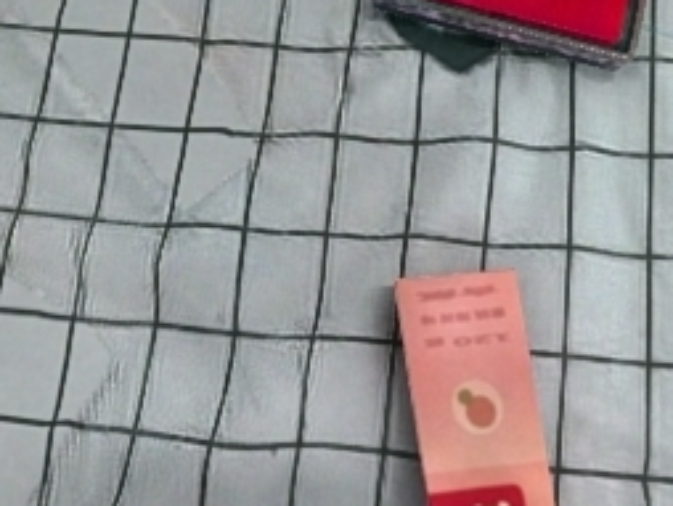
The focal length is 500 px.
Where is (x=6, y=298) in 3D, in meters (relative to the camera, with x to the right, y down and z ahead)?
(-0.154, 0.020, 0.250)

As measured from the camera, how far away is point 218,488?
0.731ft

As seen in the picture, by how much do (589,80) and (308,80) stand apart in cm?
13.7

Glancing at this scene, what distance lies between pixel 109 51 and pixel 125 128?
0.138 ft

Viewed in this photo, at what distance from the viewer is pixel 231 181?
24.4 cm

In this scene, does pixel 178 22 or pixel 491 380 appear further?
pixel 178 22

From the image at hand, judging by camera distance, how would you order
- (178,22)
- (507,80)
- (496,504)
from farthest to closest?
(178,22)
(507,80)
(496,504)

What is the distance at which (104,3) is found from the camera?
0.859 feet

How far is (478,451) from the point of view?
18.6cm

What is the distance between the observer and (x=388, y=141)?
23.8cm

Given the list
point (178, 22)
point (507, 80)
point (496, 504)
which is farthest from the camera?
point (178, 22)

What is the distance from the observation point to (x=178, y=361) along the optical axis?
239 millimetres

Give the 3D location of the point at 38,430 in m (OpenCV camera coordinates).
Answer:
(-0.134, 0.080, 0.241)

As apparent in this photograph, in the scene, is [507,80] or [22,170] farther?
[22,170]

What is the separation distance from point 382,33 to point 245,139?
0.086 m

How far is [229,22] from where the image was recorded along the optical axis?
25.3 centimetres

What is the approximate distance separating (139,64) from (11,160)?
0.257 ft

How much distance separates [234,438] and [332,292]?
75mm

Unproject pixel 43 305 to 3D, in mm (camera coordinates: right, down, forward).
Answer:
(-136, 24, 247)

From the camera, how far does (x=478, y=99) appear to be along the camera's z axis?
233 millimetres

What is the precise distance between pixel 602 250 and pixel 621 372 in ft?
0.180

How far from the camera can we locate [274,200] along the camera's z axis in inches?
9.40
